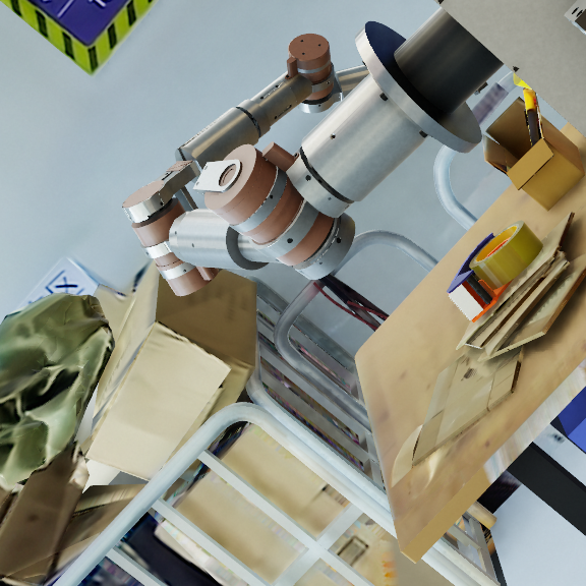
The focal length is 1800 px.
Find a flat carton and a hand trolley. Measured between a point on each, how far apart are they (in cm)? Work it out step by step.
Flat carton: at (546, 257), depth ~ 247.1 cm
Hand trolley: at (463, 218), depth ~ 356.9 cm
Difference across the image ~ 10.5 cm
Depth difference = 356.9 - 247.1 = 109.8 cm
Total distance = sqrt(difference across the image**2 + depth difference**2) = sqrt(10.5**2 + 109.8**2) = 110.3 cm
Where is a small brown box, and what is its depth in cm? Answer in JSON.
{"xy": [561, 159], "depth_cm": 268.1}
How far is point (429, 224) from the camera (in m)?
4.28
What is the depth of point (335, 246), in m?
1.99
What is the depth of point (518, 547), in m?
3.64
